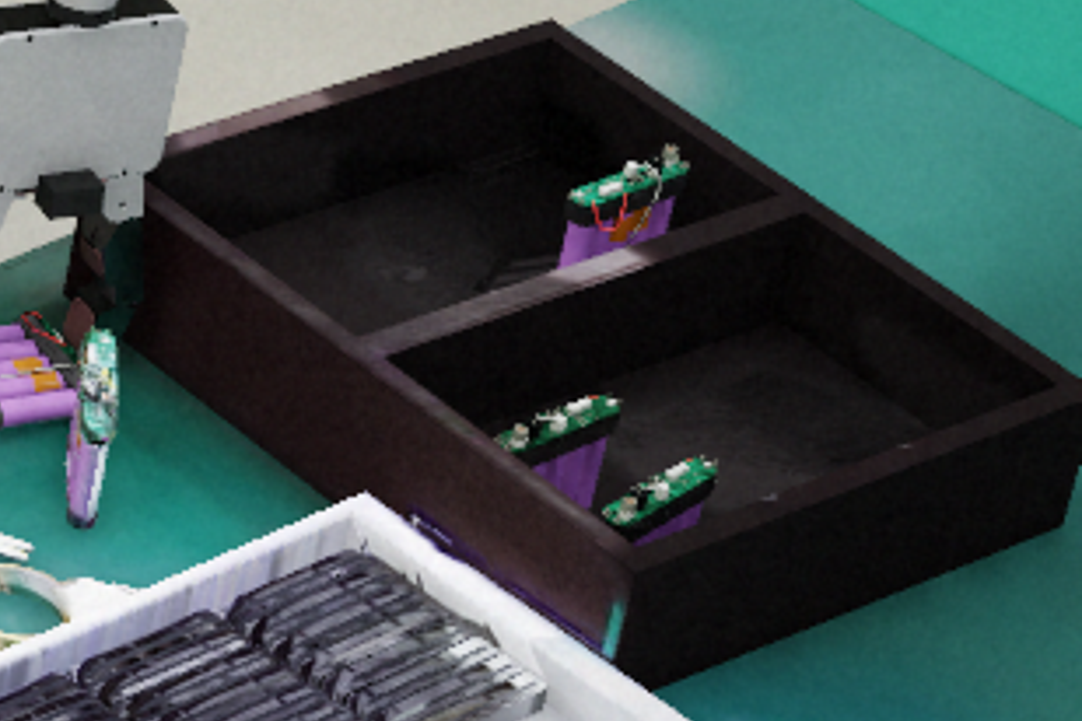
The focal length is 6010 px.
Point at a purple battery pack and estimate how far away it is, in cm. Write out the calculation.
Location: (92, 439)
Endpoints: (80, 528), (105, 329)
Size in the image = sqrt((105 - 80)^2 + (528 - 329)^2) = 201 px
Real size ≈ 14.3 cm
Distance = focal length * real size / size in the image = 6010 * 14.3 / 201 = 427.6 cm
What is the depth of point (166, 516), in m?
4.09
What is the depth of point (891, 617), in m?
4.11
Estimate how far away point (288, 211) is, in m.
4.39
